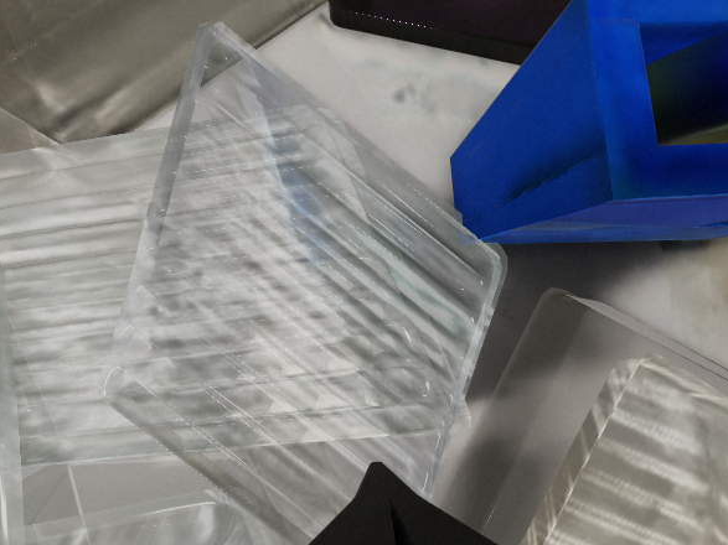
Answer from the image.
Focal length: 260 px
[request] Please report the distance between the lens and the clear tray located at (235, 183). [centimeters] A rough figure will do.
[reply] 10 cm
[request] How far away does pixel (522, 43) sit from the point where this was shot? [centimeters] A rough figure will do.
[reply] 13 cm
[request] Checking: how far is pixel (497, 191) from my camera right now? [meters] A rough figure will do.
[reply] 0.09 m
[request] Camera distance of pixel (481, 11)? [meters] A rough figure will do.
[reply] 0.13 m
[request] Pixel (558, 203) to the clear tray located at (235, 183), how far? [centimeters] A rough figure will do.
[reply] 11 cm
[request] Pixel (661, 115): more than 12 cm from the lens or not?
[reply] no
